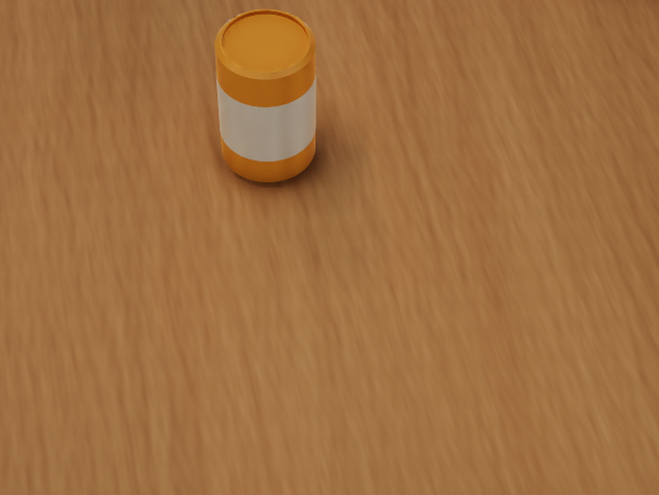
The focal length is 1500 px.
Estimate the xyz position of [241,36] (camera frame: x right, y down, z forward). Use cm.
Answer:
(-3.7, -8.8, 62.8)

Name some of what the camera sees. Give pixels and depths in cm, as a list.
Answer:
- cylindrical container (261,98): 62.1 cm

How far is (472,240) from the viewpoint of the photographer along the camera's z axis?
0.647m

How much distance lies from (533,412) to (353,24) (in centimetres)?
23.1

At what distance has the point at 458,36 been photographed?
72.5 cm

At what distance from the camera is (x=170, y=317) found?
0.621 m

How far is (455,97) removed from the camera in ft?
2.297

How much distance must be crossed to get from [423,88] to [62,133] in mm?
167

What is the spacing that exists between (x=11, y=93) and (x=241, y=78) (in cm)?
13.8

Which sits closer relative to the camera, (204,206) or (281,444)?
(281,444)

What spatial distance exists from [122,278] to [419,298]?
0.408 ft

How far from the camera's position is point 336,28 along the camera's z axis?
2.388ft

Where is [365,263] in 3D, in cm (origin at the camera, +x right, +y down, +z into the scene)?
(1.5, 0.7, 63.9)

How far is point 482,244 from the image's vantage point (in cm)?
64.6

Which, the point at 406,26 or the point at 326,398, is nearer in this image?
the point at 326,398

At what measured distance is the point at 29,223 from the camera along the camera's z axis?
651 millimetres

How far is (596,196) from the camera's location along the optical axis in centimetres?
66.3

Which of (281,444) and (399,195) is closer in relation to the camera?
(281,444)
